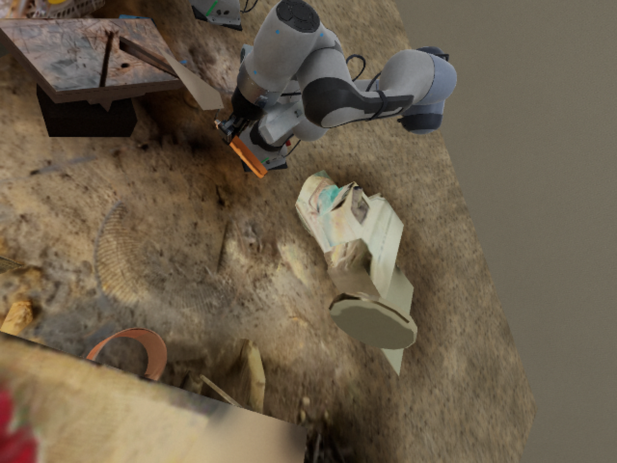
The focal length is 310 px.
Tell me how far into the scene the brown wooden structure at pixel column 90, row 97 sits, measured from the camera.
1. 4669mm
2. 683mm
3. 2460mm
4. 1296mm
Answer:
2. 683mm
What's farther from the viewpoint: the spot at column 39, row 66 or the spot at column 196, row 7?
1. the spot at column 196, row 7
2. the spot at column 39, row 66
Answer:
1. the spot at column 196, row 7
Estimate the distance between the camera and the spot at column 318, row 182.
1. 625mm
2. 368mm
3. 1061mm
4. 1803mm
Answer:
3. 1061mm
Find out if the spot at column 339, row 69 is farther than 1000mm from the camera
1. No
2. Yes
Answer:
1. No
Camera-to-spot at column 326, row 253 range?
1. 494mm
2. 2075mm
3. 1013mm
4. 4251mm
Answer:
3. 1013mm
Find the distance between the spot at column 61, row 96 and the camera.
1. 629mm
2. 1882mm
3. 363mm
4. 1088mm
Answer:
1. 629mm
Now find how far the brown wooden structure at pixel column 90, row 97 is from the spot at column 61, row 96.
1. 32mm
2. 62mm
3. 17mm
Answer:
2. 62mm
